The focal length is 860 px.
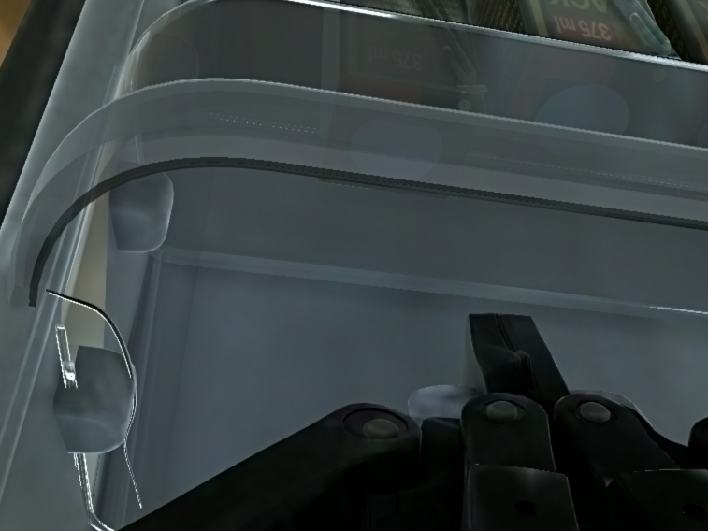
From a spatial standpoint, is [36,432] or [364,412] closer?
[364,412]

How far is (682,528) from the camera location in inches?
3.68

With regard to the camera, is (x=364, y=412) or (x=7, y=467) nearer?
(x=364, y=412)

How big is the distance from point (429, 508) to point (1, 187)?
0.567ft

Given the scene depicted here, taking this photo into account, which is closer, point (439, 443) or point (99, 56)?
point (439, 443)

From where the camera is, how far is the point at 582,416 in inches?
4.90

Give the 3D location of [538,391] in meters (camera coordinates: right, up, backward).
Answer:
(0.029, -0.020, -0.136)

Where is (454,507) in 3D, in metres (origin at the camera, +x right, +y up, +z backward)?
(0.014, -0.033, -0.119)

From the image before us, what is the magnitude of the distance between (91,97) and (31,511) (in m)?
0.100

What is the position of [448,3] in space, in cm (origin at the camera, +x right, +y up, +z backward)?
(3.7, 10.4, -33.4)

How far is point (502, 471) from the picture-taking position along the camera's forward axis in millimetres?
101

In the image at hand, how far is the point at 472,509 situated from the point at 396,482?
0.075ft

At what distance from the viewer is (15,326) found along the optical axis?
170 millimetres

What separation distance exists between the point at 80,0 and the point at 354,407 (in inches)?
9.26

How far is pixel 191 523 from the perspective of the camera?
0.317ft

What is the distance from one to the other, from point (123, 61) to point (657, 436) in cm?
17.1

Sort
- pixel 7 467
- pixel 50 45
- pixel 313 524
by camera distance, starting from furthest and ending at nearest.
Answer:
1. pixel 50 45
2. pixel 7 467
3. pixel 313 524

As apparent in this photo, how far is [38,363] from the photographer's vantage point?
173mm

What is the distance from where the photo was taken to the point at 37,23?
11.48 inches

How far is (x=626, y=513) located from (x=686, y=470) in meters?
0.010

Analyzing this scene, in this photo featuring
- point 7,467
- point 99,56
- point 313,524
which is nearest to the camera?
point 313,524

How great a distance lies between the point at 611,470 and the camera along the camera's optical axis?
110mm

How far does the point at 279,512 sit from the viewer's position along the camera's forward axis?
100 millimetres
